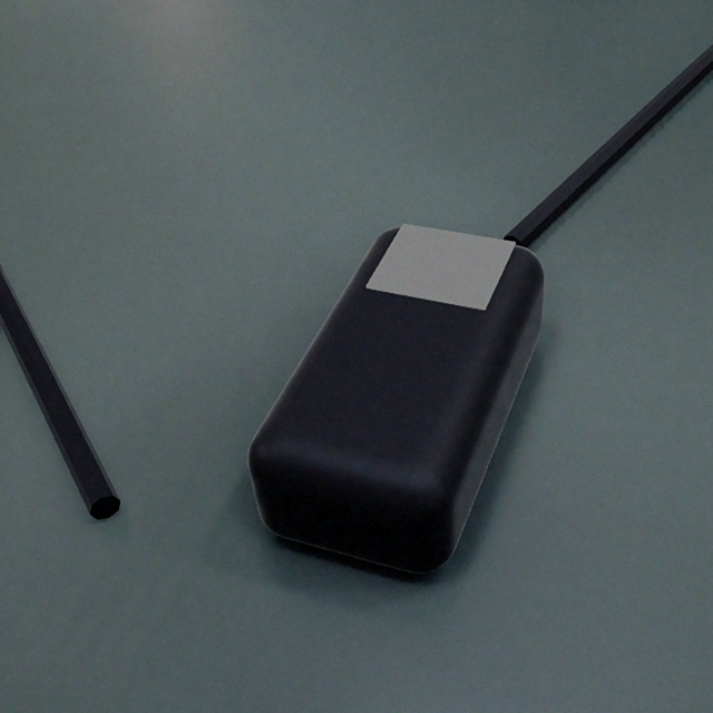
[request] If I'm looking through this camera, how far away is the spot at pixel x=547, y=364? Answer in inches. Digits only.
[reply] 10.2
[request] Which one is less deep in the scene, the black power adapter seen at x=433, y=417 or the spot at pixel x=177, y=382?
[reply] black power adapter seen at x=433, y=417
[request] How far back from the lens is the spot at pixel x=445, y=523? Answer in inches. Digits only.
[reply] 8.0
[request] How far would I have to move to get from the spot at pixel x=612, y=181 to the black power adapter seen at x=433, y=417 in a straight line? Answer in inches. Digits only.
[reply] 5.5
[request] Determine whether the spot at pixel x=115, y=185 is positioned at a distance of less than 6.9 inches from the camera.
[reply] no
